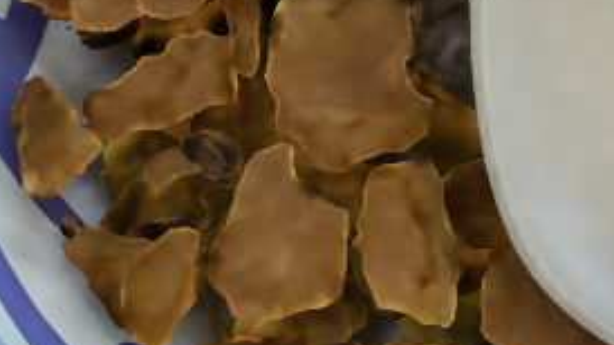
(1) how far is the bran flakes at 317,77 from pixel 95,70 in real life
(Unit: cm)
Solution: 3.6 cm
(2) Is distance camera to the bran flakes at 317,77 smaller than 5 cm?
Solution: Nope
(3) Find the distance between pixel 157,207 and the camera. (Unit: cm)
Solution: 10.8 cm
(4) Pixel 464,34 is how far from the camera in cm?
Solution: 10.4 cm
(5) how far past pixel 547,84 is pixel 95,70, depth-wise
(Unit: cm)
Solution: 2.2 cm
(6) Q: distance between pixel 547,84 and pixel 23,106 in cm?
Solution: 6.0 cm
